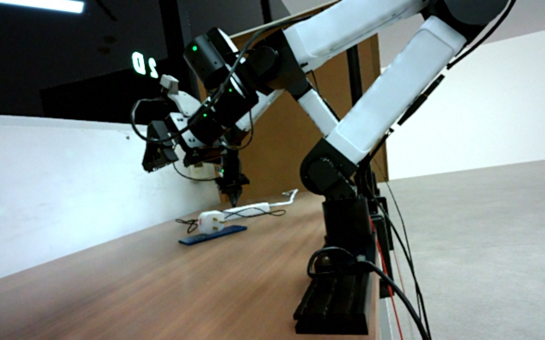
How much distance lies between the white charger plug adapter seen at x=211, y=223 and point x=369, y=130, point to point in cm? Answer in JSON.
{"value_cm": 50.1}

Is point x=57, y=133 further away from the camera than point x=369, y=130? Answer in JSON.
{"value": true}

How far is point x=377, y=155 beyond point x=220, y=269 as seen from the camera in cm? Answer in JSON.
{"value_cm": 90.2}

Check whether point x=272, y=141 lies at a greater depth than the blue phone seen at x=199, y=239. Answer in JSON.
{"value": true}

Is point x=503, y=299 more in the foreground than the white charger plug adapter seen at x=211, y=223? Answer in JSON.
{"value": false}

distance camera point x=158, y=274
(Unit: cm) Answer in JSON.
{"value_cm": 54.7}

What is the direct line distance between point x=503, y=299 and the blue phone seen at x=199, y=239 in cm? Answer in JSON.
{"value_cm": 175.4}

